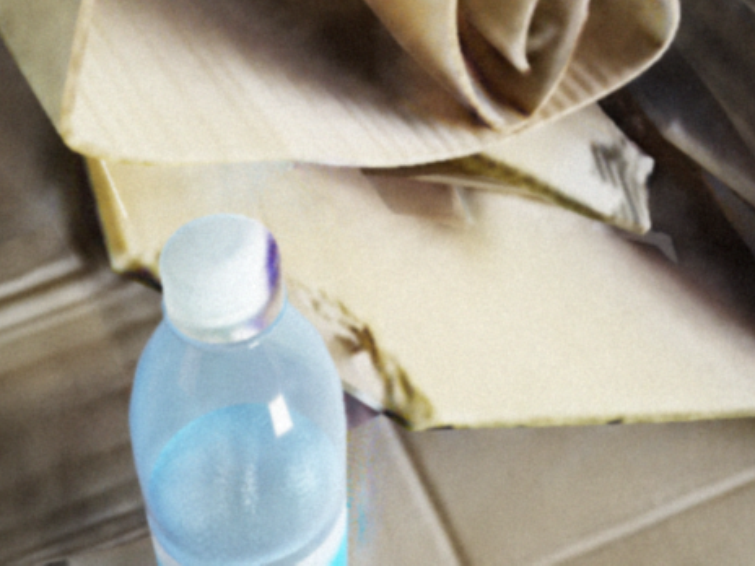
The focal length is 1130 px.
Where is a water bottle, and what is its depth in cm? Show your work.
Pixel: (261, 431)
Edge pixels: (128, 423), (346, 423)
Size in pixels = 346 - 128 = 218 px
Real size ≈ 6.2 cm
Depth = focal length × real size / size in pixels = 1130 × 6.2 / 218 = 32.1 cm
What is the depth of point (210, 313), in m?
0.284
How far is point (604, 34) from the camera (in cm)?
38.3
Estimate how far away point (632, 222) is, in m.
0.445
